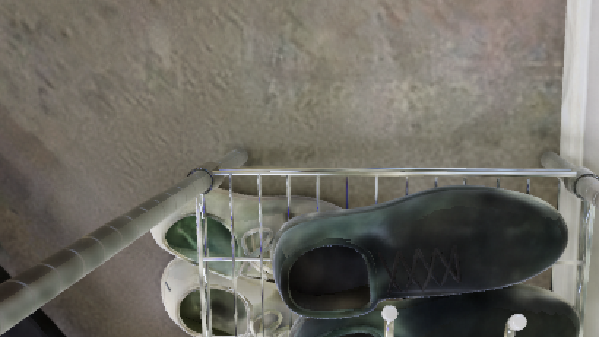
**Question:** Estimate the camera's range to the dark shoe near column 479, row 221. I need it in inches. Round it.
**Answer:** 21 in

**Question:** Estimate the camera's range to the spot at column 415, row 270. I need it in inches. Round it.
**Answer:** 20 in

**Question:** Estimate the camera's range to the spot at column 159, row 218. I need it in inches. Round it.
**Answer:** 19 in

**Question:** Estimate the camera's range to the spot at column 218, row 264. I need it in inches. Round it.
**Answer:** 29 in

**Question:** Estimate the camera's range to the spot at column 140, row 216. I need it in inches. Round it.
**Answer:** 18 in

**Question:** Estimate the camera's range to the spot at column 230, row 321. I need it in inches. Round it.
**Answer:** 31 in

